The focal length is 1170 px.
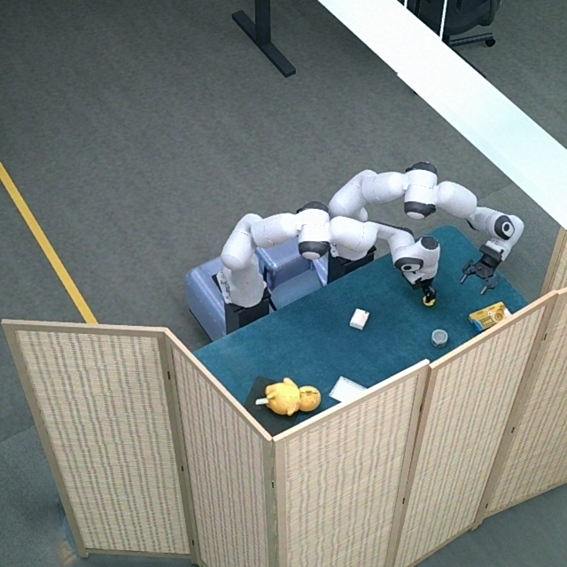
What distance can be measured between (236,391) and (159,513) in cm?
55.8

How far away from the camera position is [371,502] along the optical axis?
13.081 ft

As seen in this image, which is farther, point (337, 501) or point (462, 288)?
point (462, 288)

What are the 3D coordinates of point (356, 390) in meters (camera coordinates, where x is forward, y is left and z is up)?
(4.493, -0.281, -0.410)

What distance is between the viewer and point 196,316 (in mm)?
5417

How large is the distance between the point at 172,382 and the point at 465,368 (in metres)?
0.921

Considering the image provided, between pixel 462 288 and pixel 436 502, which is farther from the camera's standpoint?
pixel 462 288

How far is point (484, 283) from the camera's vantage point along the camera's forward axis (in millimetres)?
4799

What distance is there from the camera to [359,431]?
3.524 metres

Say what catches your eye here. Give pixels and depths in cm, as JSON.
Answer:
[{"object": "yellow plush toy", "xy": [276, 397], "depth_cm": 436.8}]

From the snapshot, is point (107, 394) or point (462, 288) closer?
point (107, 394)

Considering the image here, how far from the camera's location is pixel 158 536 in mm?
4687

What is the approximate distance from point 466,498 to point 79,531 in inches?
60.84

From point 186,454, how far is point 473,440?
101.0 cm

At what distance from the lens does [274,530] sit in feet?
12.243

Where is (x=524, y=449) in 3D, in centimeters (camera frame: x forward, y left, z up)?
(451.0, -92.7, -64.0)

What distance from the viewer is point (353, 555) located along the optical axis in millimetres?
4264

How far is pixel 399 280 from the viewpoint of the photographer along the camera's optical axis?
481.2 centimetres
